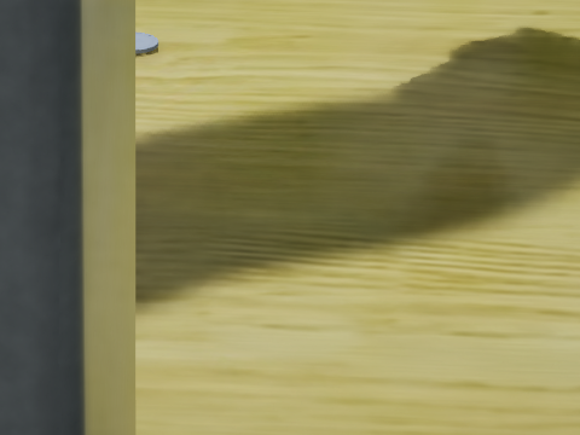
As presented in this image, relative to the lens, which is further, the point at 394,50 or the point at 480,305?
the point at 394,50

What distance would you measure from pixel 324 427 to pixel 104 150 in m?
0.299

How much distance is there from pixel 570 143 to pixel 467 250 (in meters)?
0.103

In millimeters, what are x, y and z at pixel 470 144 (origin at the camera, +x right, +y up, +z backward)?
(62, 25, -1047)

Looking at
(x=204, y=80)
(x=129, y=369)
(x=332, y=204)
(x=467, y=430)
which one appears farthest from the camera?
(x=204, y=80)

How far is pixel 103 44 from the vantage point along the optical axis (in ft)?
1.808

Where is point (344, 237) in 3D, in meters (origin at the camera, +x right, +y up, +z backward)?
(0.018, -0.006, -0.971)

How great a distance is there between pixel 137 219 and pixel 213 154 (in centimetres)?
6.2

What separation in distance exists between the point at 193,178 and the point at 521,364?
0.559 ft

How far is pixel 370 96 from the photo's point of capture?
108.8cm

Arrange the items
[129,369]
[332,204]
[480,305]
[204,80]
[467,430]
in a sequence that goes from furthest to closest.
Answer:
[204,80]
[332,204]
[480,305]
[467,430]
[129,369]

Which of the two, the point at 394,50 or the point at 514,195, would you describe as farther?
the point at 394,50

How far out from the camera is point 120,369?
2.046 feet

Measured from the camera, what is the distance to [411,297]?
3.048 ft

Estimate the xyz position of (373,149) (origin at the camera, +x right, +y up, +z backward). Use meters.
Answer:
(0.029, 0.023, -1.041)

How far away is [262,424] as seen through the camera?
33.42 inches

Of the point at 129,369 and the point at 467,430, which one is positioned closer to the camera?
the point at 129,369

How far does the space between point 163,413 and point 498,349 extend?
4.23 inches

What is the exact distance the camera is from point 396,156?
1035 mm

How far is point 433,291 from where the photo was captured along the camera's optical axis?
93.3cm

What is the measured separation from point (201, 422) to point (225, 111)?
24.1 cm

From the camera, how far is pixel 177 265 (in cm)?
94.8

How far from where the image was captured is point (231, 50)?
112.9 centimetres
